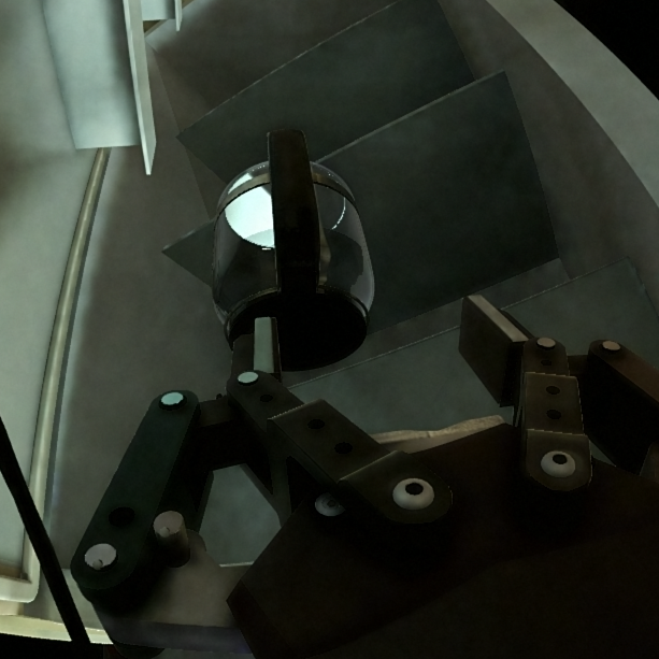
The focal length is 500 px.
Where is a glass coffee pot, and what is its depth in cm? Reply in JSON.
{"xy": [310, 284], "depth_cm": 35.0}
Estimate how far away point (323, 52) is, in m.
0.576
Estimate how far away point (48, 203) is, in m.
0.391
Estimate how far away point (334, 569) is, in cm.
6.8
